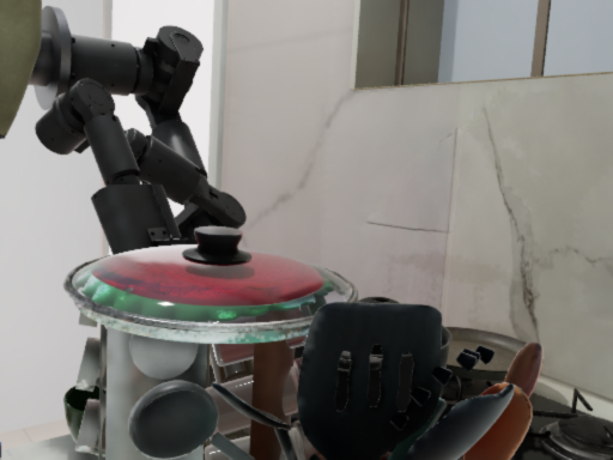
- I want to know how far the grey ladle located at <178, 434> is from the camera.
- 425 millimeters.
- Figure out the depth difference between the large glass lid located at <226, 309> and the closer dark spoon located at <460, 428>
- 88 millimeters.
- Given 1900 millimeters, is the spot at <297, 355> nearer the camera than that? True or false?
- True.
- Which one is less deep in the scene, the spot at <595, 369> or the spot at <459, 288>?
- The spot at <595, 369>.
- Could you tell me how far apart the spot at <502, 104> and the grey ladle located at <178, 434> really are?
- 940 millimeters.
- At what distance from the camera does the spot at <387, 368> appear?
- 336 millimeters.
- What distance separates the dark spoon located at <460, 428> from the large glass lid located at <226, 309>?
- 170 millimeters.
